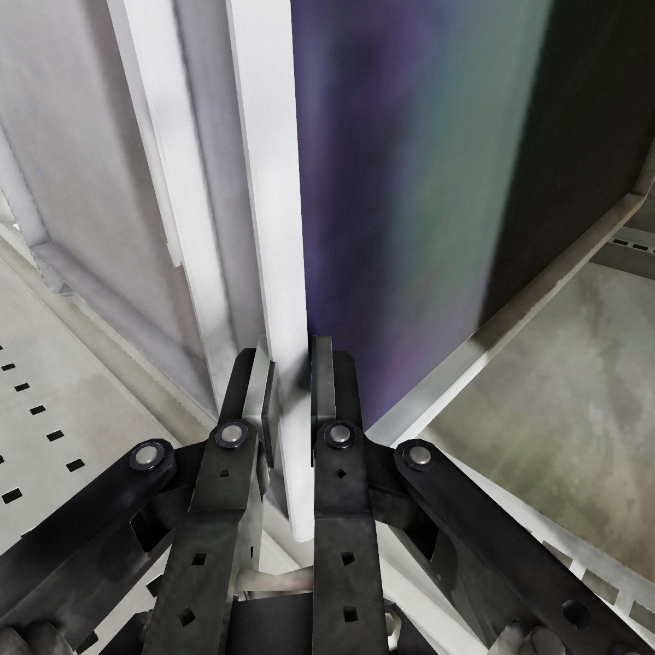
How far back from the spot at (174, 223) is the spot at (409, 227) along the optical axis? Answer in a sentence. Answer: The front-to-back separation from the spot at (174, 223) back to the spot at (409, 227) is 0.044 m.
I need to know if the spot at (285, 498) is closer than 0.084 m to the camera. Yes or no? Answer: No.
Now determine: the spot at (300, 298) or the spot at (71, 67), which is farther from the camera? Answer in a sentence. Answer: Of the two, the spot at (300, 298) and the spot at (71, 67), the farther is the spot at (71, 67).
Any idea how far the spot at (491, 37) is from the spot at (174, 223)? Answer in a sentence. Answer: The Euclidean distance from the spot at (491, 37) to the spot at (174, 223) measures 0.140 m.
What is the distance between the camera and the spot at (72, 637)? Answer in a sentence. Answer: Seen from the camera, the spot at (72, 637) lies at a depth of 0.088 m.
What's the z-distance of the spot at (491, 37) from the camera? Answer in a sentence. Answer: Along the camera's viewing axis, the spot at (491, 37) is 0.165 m out.
